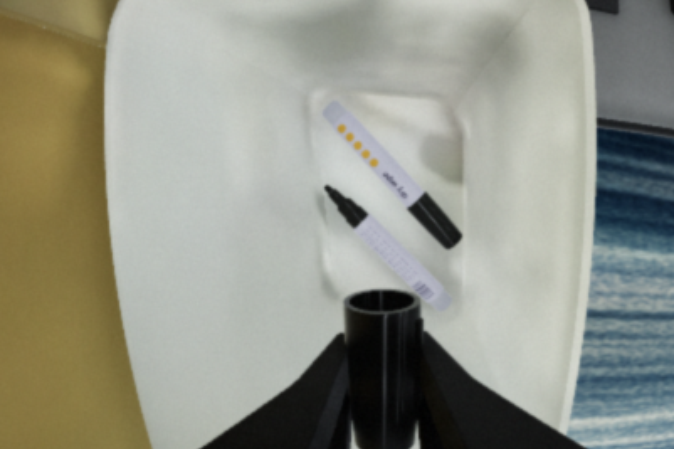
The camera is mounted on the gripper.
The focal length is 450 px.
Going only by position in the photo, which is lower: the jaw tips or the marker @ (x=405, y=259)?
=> the jaw tips
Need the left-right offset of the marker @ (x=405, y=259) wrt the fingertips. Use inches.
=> right by 0.7 inches
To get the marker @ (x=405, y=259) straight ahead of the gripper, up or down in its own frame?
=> down
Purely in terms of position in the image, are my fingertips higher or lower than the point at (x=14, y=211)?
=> lower
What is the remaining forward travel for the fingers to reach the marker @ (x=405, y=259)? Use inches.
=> 7.0 inches
